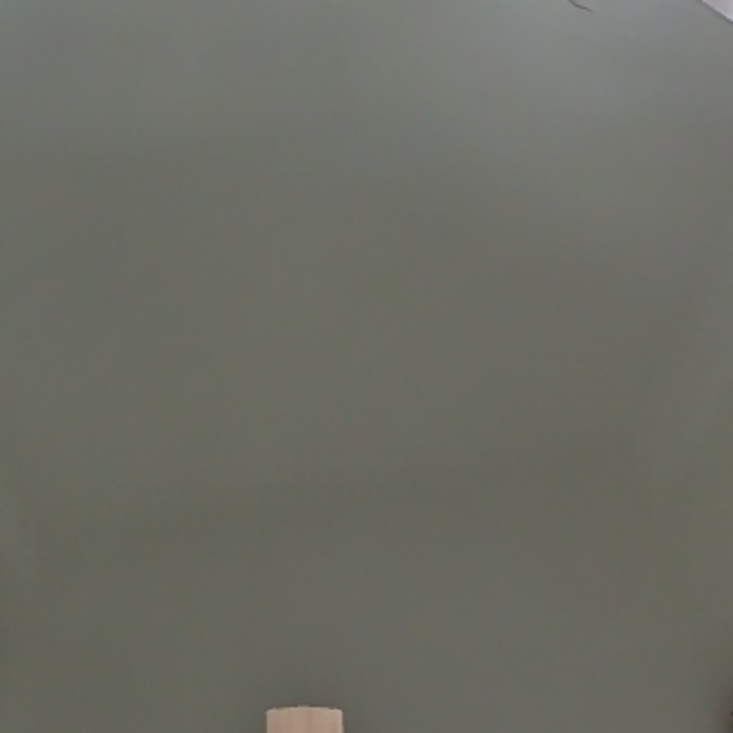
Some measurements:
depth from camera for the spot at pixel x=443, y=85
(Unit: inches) Looks like 13.7 in.
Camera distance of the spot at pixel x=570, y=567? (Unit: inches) Roughly 6.8 in.
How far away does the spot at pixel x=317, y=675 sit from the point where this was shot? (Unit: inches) Looks like 5.9 in.
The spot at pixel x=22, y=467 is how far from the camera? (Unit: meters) The depth is 0.180 m.
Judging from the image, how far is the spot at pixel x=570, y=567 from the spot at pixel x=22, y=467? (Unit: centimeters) They're about 14.1 cm apart.
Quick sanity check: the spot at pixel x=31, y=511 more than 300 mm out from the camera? no
